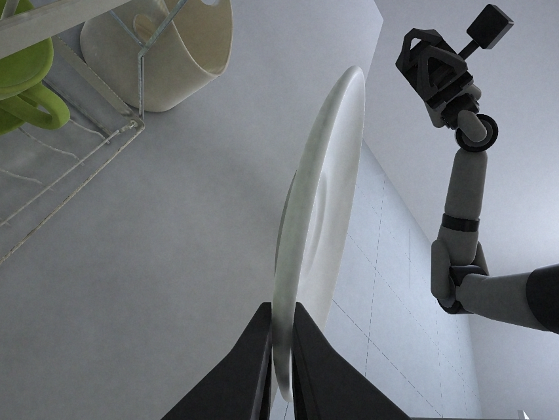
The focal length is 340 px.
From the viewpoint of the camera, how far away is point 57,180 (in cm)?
27.5

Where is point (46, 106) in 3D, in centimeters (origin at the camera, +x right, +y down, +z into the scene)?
(-15.6, -6.9, 23.2)

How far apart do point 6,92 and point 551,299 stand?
0.544 m

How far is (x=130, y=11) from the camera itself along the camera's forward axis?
31.4 cm

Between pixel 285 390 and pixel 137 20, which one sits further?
pixel 137 20

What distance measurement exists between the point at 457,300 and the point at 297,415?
585 millimetres

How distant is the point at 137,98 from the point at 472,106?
494 mm

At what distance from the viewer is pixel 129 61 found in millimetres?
351

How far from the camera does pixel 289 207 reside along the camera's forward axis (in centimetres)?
9.4

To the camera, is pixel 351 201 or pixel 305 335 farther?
pixel 351 201

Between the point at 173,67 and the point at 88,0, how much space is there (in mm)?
272

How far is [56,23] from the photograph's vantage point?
3.70 inches

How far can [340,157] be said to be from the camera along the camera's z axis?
17.6 centimetres

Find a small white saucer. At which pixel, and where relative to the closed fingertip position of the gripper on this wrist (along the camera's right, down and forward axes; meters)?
(317,255), offset (0.020, -0.011, 0.068)

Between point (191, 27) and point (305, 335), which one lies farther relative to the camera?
point (191, 27)

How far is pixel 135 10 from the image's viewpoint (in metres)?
0.310

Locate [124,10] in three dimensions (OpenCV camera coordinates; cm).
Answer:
(-14.2, -18.4, 31.6)

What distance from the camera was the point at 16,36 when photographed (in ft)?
0.272
